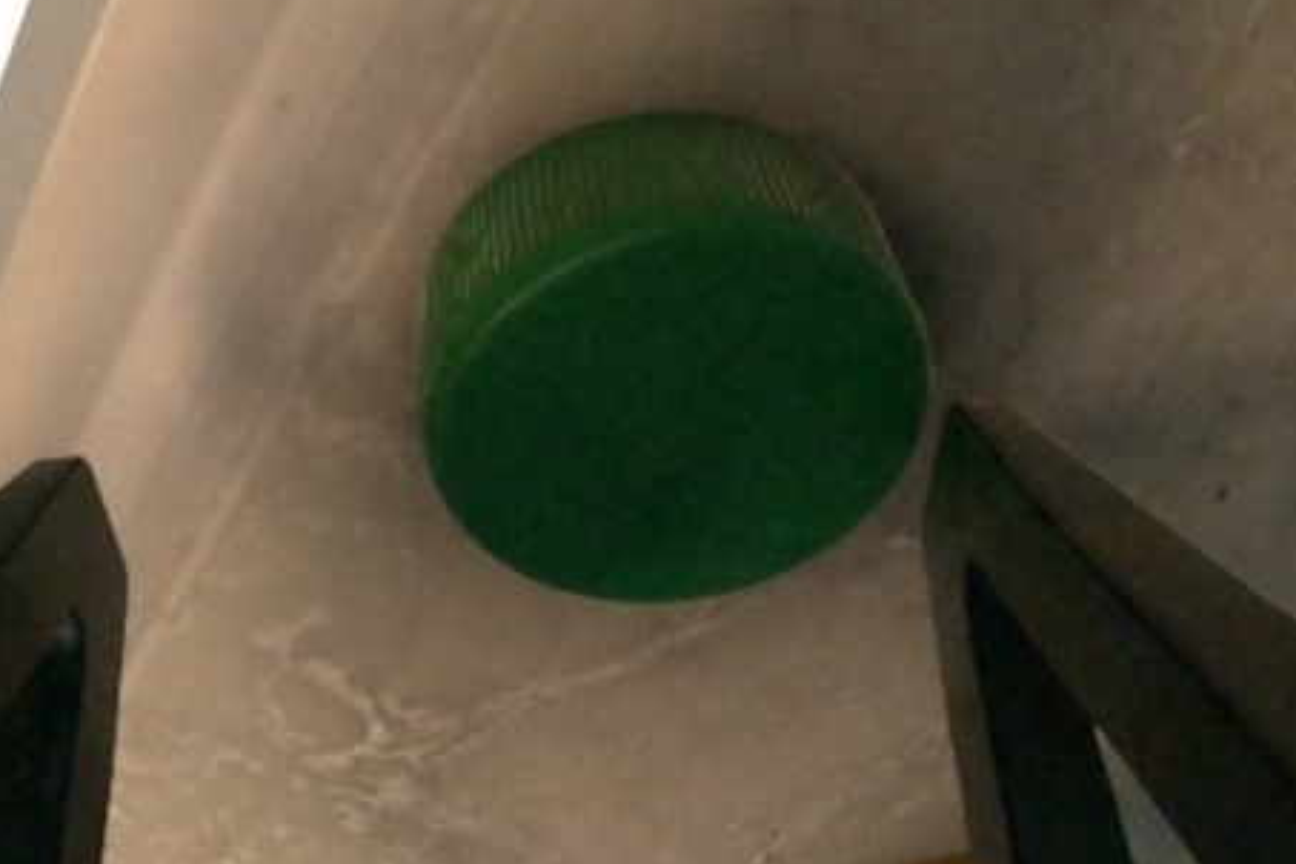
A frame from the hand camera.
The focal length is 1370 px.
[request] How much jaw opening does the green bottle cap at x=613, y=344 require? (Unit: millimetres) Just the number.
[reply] 38
